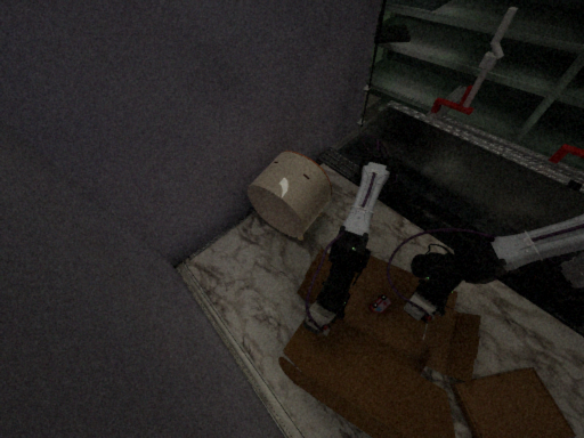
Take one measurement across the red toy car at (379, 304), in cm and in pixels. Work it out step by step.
Physical size ≈ 6.8 cm
Edges: (372, 312), (388, 297)
Size in pixels = √((388 − 372)² + (312 − 297)²) = 22 px
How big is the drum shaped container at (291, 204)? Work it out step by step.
Physical size ≈ 23.0 cm
Edges: (265, 168), (318, 216)
Size in pixels = √((318 − 265)² + (216 − 168)²) = 72 px
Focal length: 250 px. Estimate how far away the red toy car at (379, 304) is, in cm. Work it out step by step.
Distance from the camera = focal length × physical size / size in pixels = 250 × 6.8 / 22 = 77.3 cm
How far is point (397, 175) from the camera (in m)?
1.030
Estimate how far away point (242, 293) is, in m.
0.809
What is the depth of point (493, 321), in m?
0.707
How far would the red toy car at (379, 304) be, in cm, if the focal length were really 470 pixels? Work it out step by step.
Distance from the camera = focal length × physical size / size in pixels = 470 × 6.8 / 22 = 145.3 cm
